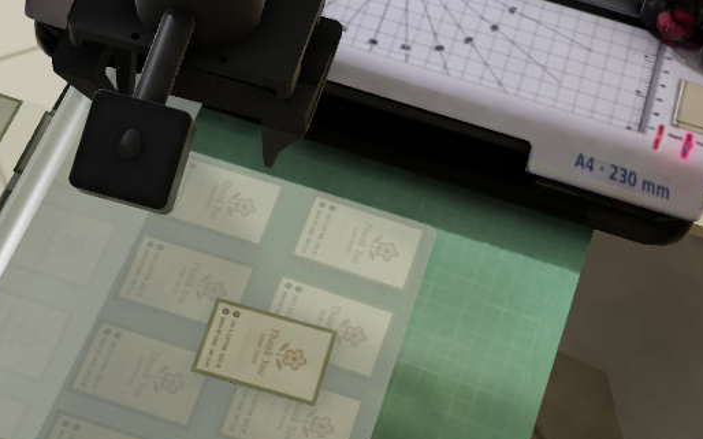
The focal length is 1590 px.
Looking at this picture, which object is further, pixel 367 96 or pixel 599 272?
pixel 599 272

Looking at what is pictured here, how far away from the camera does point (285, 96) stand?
0.688 m

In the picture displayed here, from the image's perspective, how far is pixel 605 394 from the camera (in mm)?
1923

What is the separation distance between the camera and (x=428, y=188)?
2.904ft

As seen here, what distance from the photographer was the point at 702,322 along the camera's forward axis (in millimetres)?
1281

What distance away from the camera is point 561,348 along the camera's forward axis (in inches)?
55.63

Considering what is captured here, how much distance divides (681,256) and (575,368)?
699 mm

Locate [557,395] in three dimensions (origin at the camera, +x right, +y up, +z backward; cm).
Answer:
(24.5, -21.0, -191.5)

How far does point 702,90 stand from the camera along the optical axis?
0.856 m

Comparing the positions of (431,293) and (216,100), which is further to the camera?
(431,293)

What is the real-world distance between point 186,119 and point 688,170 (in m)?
0.308

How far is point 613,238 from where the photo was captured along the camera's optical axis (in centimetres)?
127.6

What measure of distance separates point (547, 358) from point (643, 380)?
1.812 feet

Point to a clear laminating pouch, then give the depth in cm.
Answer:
[55, 287], 75.9 cm

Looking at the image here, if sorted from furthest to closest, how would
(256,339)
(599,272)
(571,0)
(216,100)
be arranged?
(599,272) → (571,0) → (256,339) → (216,100)

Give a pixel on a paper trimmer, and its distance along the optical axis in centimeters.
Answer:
(503, 56), 85.7 centimeters

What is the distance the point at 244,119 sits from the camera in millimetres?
888

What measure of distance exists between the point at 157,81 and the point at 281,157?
0.240 m

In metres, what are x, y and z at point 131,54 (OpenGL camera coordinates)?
(-0.106, 0.080, -0.763)
